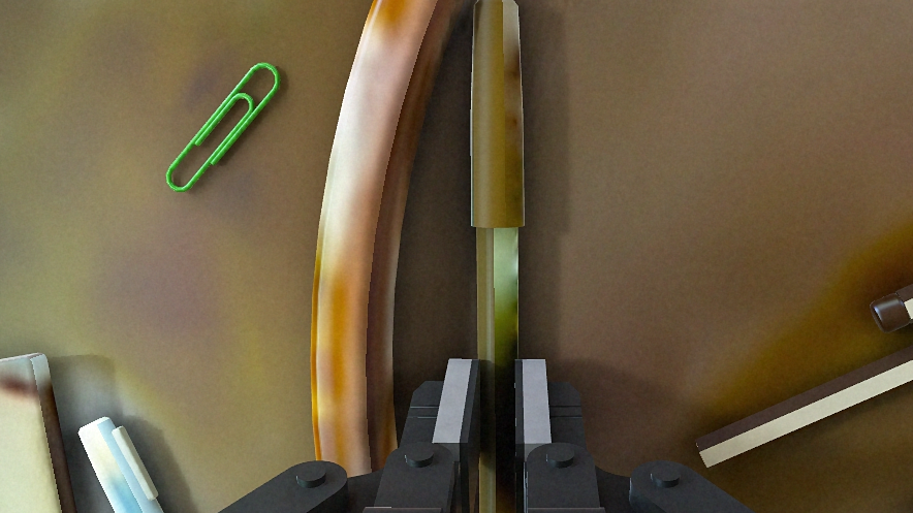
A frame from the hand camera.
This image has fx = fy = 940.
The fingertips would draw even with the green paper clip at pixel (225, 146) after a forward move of 2.1 inches.
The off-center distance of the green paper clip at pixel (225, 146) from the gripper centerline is 2.7 inches to the left.
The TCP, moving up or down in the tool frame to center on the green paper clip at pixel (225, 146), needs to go 1.8 inches up.
